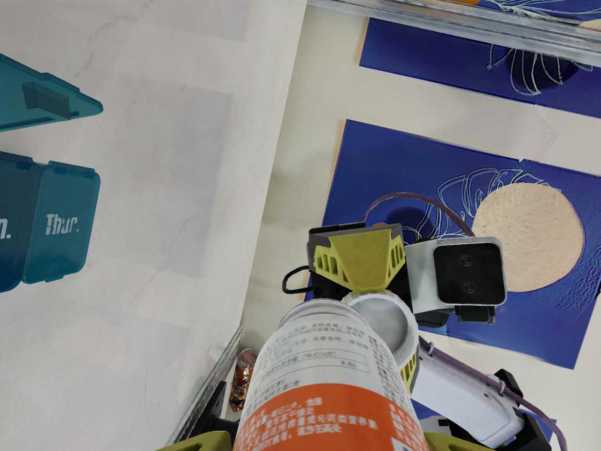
please estimate depth for the point at 4,447
I need it in meters.
0.151
How far is the point at 404,308 from the point at 342,380? I need it in meters.
0.104
Compute the norm of the vector from the point at 4,447 to the point at 518,300. I need it in meters.
0.860
